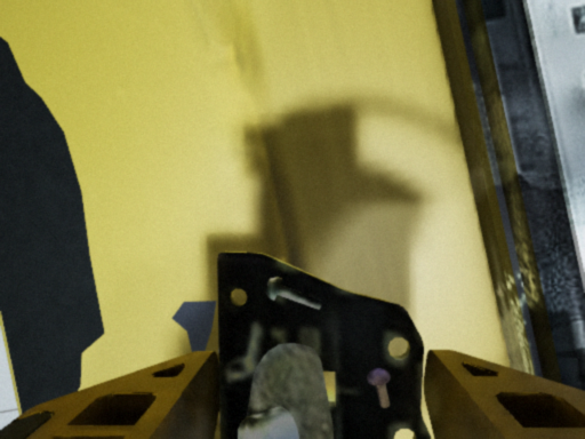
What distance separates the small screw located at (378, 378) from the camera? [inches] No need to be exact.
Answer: about 3 in
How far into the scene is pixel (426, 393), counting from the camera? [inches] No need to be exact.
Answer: about 4 in
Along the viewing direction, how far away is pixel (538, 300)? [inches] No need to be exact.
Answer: about 6 in
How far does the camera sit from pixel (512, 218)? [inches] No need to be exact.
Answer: about 7 in
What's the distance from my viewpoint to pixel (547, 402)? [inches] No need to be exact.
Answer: about 3 in
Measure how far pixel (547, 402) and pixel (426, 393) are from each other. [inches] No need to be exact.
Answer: about 1 in
